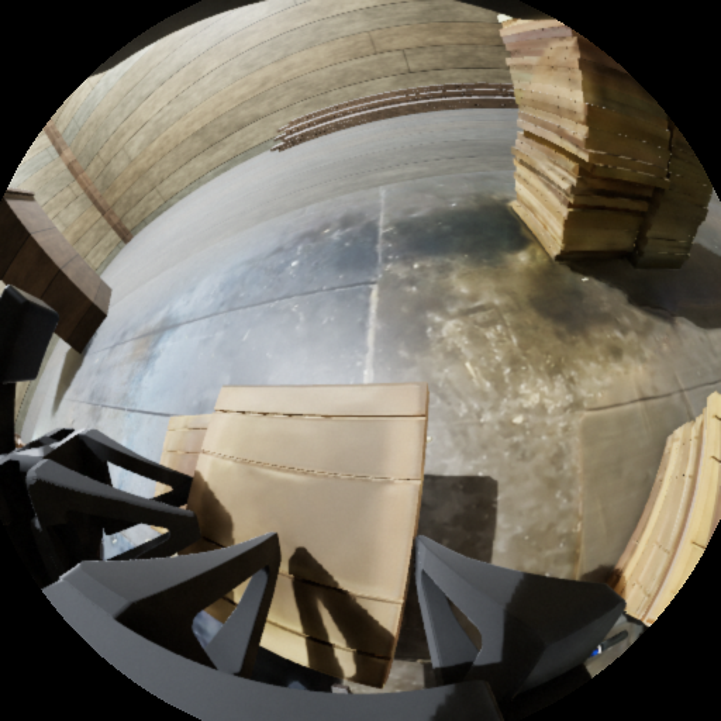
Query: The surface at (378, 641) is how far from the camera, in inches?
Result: 2.4 inches from the camera.
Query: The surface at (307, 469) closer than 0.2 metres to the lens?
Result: yes
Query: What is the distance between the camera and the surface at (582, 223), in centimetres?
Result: The camera is 18.3 centimetres from the surface at (582, 223).
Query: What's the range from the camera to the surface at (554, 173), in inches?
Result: 6.8 inches.
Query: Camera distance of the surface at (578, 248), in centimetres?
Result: Approximately 20.8 centimetres.
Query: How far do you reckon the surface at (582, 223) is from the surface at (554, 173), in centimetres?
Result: I'd say 5.7 centimetres.
